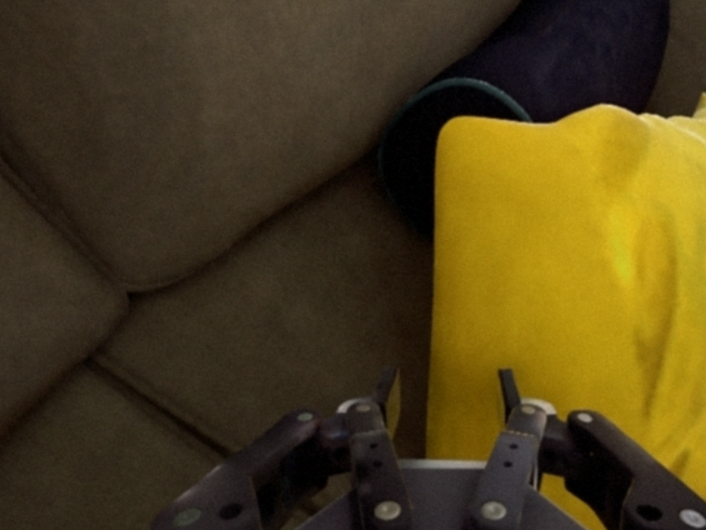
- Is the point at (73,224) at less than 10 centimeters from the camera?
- no
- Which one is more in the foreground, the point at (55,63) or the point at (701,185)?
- the point at (55,63)
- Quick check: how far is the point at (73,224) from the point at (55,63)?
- about 8.0 centimeters
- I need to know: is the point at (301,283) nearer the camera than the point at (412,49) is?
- no
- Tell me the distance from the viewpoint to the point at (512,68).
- about 22.4 centimeters
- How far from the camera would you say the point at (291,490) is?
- about 15.2 centimeters
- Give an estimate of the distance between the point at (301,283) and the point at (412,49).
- about 15.9 centimeters
